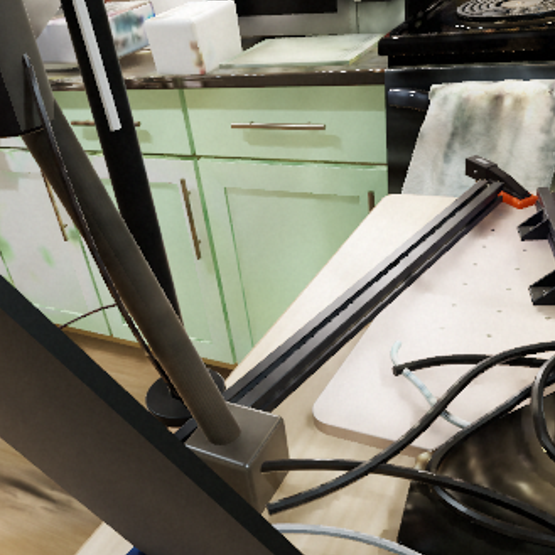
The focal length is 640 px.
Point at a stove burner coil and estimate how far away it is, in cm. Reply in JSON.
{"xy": [527, 7], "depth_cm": 96.4}
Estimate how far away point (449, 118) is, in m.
0.93
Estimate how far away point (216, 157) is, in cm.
138.2
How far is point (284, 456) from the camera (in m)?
0.46
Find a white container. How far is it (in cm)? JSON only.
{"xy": [171, 39], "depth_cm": 122.7}
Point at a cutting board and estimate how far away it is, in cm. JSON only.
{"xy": [331, 54], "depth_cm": 116.6}
